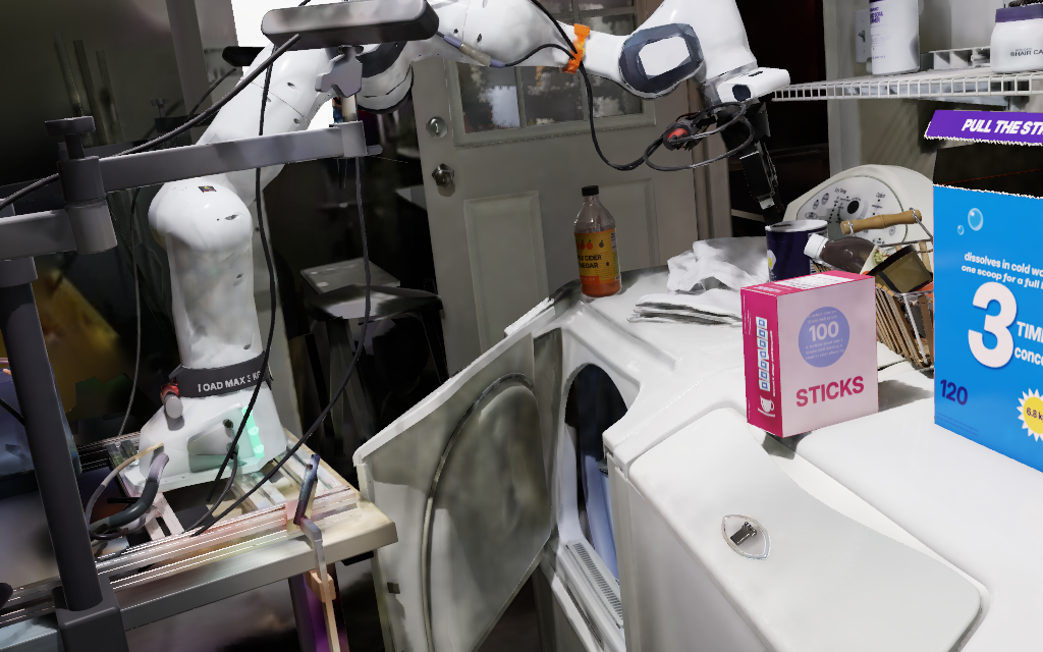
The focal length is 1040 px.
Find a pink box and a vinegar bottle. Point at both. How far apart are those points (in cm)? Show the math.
Pink box: at (802, 333), depth ≈ 103.1 cm
Vinegar bottle: at (594, 239), depth ≈ 174.4 cm
Gap across the image ≈ 21.8 cm
Depth gap = 174.4 − 103.1 = 71.3 cm
Total distance = √(gap across the image² + depth gap²) = √(21.8² + 71.3²) = 74.6 cm
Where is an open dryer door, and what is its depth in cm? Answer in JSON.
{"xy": [441, 462], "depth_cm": 146.3}
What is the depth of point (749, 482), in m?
1.045
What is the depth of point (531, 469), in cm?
177.7
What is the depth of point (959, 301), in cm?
95.9
